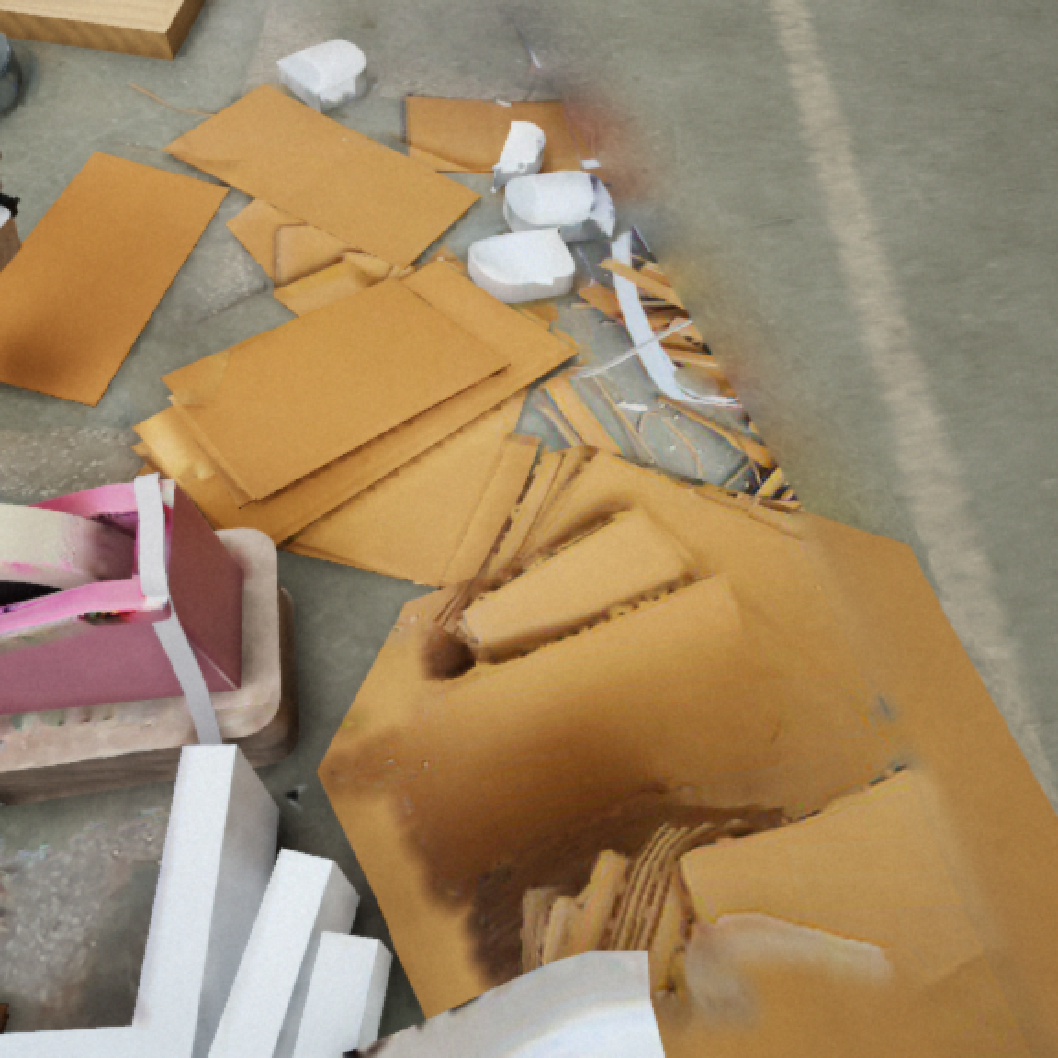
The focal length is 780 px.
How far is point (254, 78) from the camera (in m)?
0.737
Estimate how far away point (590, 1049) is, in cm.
22.9
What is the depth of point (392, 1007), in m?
0.387
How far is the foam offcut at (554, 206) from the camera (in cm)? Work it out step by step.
Physical span ≈ 9.3 cm
Edges: (503, 206), (613, 206)
Apparent span = 613 − 503 = 110 px
Depth = focal length × physical span / apparent span = 780 × 9.3 / 110 = 65.9 cm
